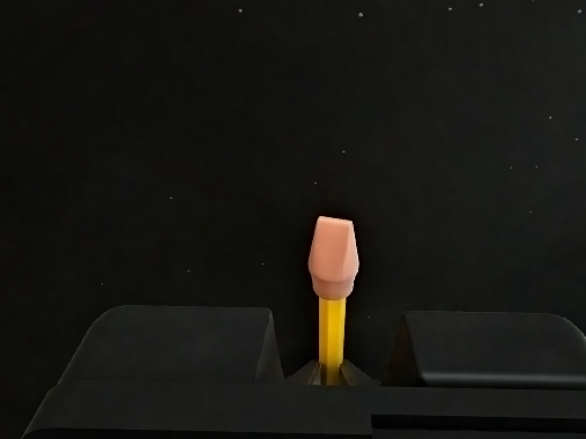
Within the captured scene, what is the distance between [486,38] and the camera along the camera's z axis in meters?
0.10

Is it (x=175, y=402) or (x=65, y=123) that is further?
(x=65, y=123)

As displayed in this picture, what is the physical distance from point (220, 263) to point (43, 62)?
6.3 cm

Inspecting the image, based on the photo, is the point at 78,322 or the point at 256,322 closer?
the point at 256,322

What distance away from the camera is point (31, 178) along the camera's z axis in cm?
12.6

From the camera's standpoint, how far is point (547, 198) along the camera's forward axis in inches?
4.58

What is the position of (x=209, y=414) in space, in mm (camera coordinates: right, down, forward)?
(-7, 17, 39)

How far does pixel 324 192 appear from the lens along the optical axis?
0.12m

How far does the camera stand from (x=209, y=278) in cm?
14.0

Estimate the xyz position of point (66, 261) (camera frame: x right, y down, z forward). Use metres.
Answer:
(-0.066, 0.013, 0.140)

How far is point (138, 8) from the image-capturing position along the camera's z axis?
10.2cm

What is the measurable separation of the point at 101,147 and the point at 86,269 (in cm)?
4.2

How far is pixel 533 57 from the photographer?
10.0 centimetres

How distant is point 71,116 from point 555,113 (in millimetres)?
111

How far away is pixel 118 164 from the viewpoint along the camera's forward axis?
0.399 ft

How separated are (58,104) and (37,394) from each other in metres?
0.12

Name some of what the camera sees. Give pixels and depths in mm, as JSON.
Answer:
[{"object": "yellow pencil", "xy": [332, 276], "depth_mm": 119}]

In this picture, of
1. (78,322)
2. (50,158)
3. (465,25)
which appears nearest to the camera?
(465,25)
